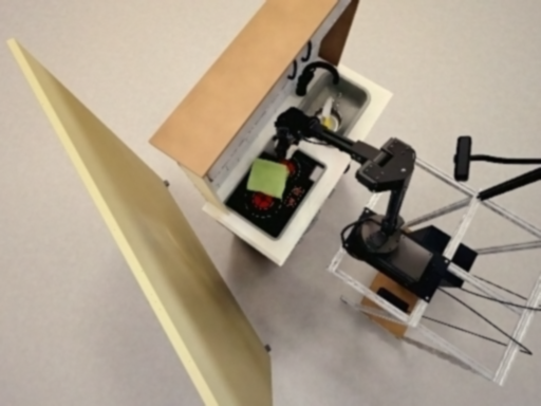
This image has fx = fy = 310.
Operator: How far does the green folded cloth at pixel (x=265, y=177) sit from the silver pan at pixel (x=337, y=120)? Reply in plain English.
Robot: Close to 0.34 m.
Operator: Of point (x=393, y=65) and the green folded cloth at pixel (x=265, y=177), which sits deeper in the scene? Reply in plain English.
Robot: Point (x=393, y=65) is further.
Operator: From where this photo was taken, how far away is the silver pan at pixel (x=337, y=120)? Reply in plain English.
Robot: Maybe 1.04 m.
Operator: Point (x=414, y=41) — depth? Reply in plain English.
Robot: It's about 1.85 m away.
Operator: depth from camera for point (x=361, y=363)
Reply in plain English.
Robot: Its depth is about 1.42 m.
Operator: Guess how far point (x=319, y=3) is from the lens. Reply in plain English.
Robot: 0.54 m or so.
